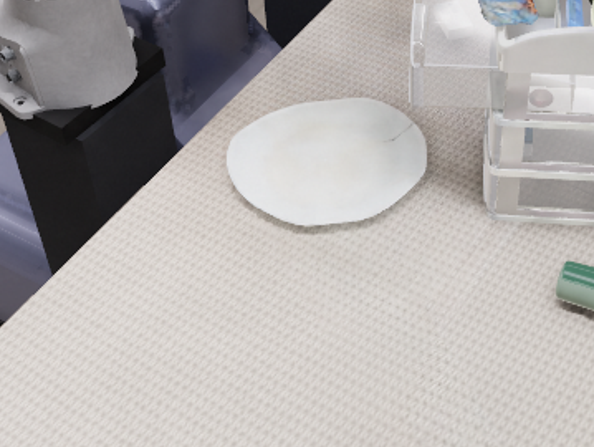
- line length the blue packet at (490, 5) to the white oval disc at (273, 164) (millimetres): 307
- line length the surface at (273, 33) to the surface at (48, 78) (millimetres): 571
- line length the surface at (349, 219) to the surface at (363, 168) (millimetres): 89
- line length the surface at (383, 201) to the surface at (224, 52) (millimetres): 495
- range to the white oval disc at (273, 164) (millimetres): 1181
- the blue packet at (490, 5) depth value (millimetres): 982
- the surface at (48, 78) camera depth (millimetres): 1209
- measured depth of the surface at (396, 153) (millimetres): 1180
